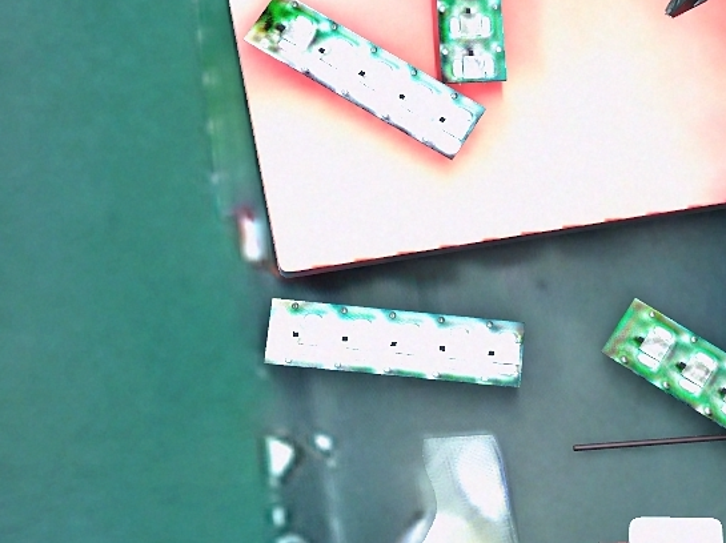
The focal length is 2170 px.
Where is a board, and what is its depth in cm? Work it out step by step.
Pixel: (368, 87)
Endpoints: (261, 14), (468, 134)
Size in pixels = √((468 - 261)² + (134 - 14)²) = 239 px
True size ≈ 15.4 cm
Distance = focal length · true size / size in pixels = 2170 · 15.4 / 239 = 139.8 cm
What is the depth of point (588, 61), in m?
1.405
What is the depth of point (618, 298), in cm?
135.8
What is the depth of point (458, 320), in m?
1.321
